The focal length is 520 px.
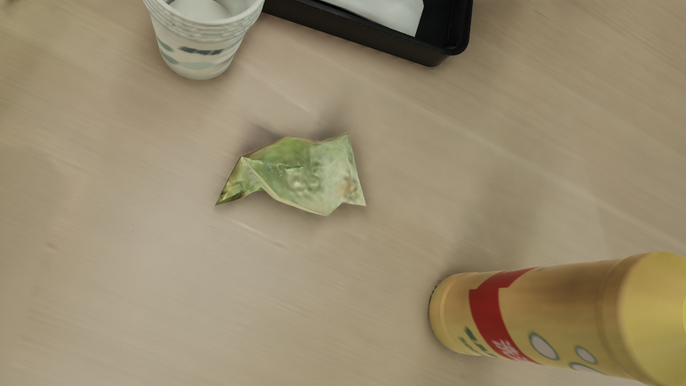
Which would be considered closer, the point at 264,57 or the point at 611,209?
the point at 264,57

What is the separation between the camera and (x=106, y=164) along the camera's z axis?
1.144 ft

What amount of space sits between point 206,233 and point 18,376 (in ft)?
0.45

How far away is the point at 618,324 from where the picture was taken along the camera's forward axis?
22.8cm

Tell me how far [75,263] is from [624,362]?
0.31m

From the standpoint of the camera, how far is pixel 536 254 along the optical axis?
0.44m

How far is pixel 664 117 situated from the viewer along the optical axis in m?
0.52

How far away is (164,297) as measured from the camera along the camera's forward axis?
1.126ft

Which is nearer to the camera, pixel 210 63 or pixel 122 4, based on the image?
pixel 210 63

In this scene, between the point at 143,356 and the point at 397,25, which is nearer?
the point at 143,356

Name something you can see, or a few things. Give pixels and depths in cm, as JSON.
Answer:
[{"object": "crumpled green bag", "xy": [329, 161], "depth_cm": 35.3}, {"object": "yellow bottle", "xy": [611, 325], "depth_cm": 23.1}]

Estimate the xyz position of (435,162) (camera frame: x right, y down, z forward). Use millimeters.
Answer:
(76, -25, 428)

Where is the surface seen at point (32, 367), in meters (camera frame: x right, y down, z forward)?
(-0.187, 0.105, 0.313)

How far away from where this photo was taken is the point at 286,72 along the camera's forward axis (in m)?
0.40

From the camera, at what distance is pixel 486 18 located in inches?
18.73

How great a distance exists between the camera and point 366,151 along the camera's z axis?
41.1 cm

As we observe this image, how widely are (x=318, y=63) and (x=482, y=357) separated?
0.871 ft

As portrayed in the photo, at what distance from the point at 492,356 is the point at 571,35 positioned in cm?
32.9
